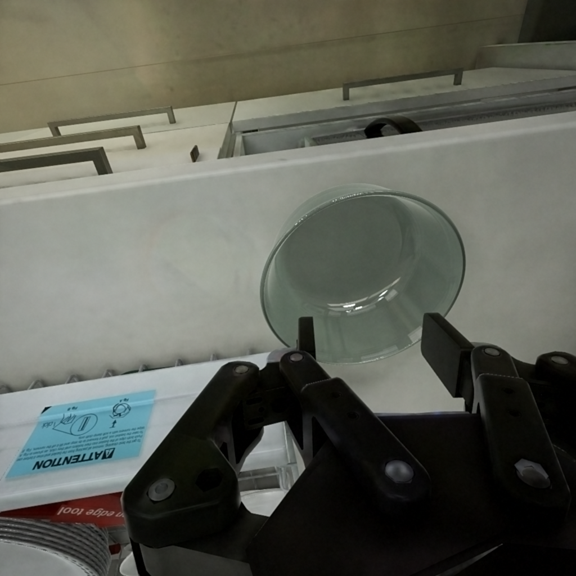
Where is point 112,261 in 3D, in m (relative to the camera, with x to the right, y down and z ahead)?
(-0.146, -0.022, 0.288)

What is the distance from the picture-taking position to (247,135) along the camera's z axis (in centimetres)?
61.3

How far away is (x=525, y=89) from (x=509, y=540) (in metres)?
0.803

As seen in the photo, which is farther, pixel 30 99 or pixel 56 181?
pixel 30 99

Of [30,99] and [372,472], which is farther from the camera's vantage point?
[30,99]

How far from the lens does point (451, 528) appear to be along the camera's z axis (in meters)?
0.063

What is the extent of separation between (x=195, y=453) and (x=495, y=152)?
29.7 centimetres

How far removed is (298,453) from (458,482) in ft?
1.440

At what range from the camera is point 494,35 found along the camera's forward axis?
94.0 cm

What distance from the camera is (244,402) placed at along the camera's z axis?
112 millimetres

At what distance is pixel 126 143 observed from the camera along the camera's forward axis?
54.4 centimetres

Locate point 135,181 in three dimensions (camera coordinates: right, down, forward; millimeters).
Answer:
(-114, -79, 257)

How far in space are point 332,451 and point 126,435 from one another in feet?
0.755

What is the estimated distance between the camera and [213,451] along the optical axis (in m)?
0.080

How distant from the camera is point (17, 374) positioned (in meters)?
0.346

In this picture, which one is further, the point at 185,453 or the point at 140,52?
the point at 140,52

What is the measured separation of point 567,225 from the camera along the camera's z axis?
310 millimetres
